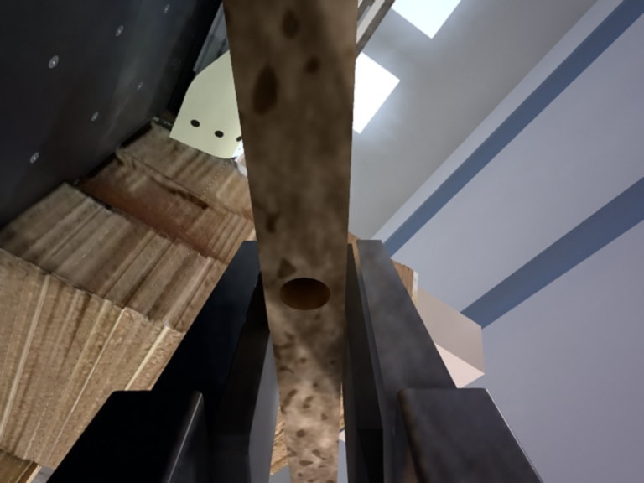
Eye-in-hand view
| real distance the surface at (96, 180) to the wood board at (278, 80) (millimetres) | 487 |
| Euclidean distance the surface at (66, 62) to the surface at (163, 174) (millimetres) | 216 |
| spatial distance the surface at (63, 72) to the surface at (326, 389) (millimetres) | 326 |
